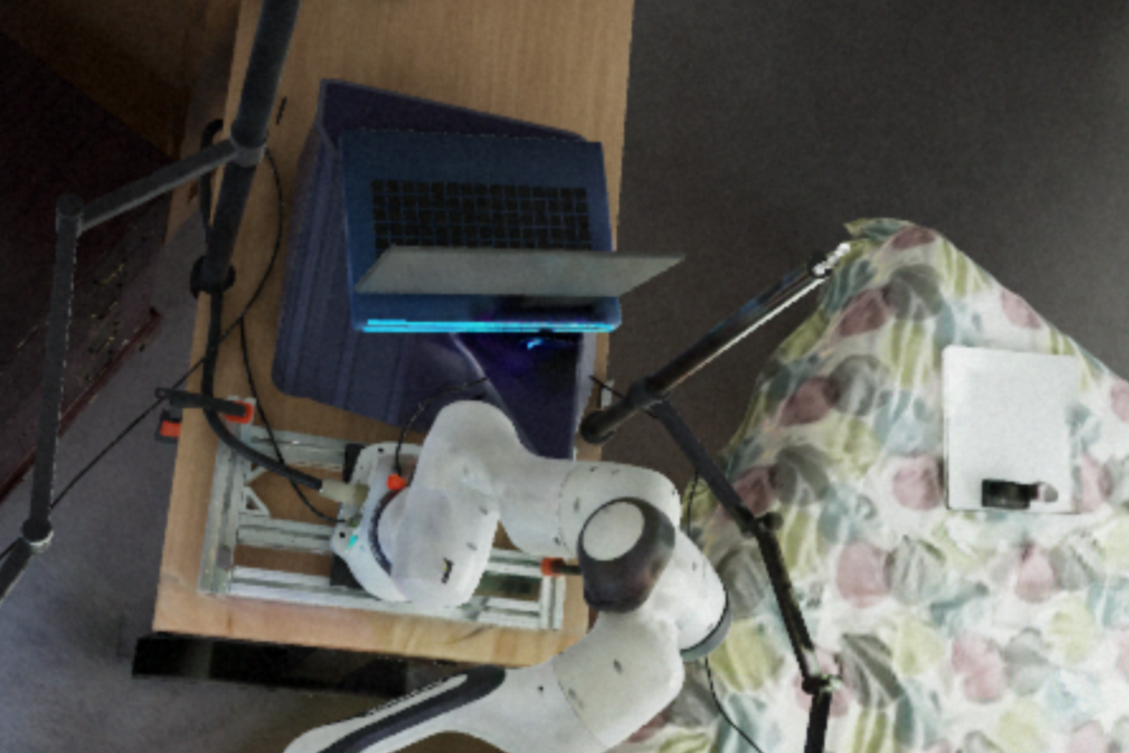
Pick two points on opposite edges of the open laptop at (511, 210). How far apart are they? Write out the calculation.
Real size ≈ 27.6 cm
Edge pixels: (511, 137), (511, 331)
Apparent size = 331 - 137 = 194 px
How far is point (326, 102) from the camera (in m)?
2.03
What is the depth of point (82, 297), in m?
2.20
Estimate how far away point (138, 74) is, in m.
2.28
